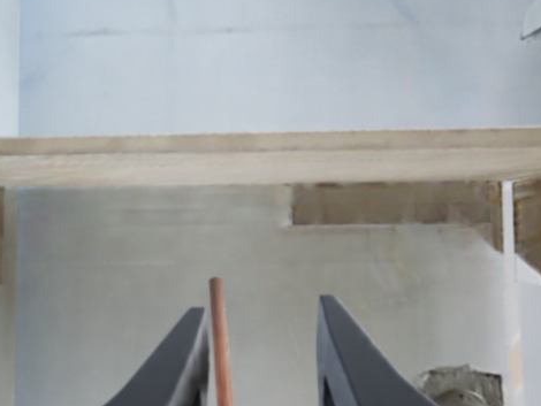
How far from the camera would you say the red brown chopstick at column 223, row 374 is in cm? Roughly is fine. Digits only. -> 20
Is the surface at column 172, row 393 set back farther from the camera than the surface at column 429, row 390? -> No
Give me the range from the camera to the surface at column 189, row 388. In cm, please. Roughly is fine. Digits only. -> 9
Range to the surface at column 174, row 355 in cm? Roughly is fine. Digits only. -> 9
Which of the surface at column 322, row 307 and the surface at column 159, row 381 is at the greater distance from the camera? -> surface at column 322, row 307
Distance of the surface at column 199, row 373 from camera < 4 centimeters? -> No
